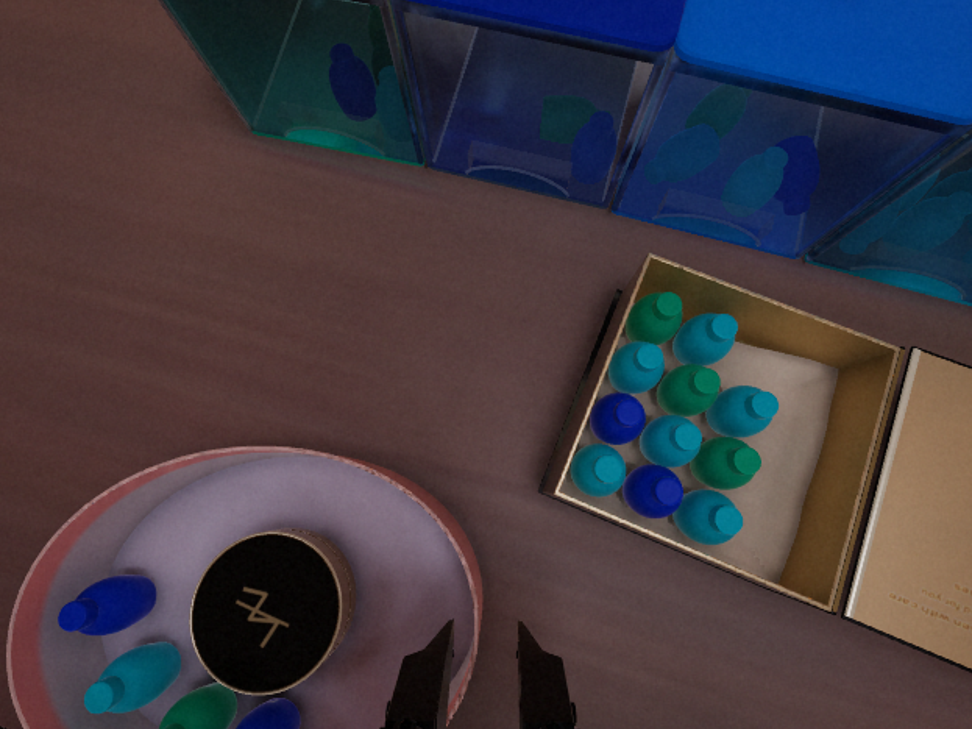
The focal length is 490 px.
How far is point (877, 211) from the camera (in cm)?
24.4
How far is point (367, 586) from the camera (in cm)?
26.4
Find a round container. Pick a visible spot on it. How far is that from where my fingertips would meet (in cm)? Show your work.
Where the fingertips would meet: at (483, 628), depth ≈ 18.0 cm
Round container: at (255, 620), depth ≈ 23.6 cm
Ahead = object depth - fingertip depth = 23.6 - 18.0 = 5.6 cm
Right of the fingertips ≈ -11.1 cm
Down from the fingertips ≈ 2.4 cm
Straight-line distance = √(ahead² + right² + down²) = √(5.6² + (-11.1)² + 2.4²) = 12.7 cm
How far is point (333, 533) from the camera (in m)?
0.270
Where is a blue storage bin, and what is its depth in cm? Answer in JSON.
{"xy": [801, 44], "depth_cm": 19.2}
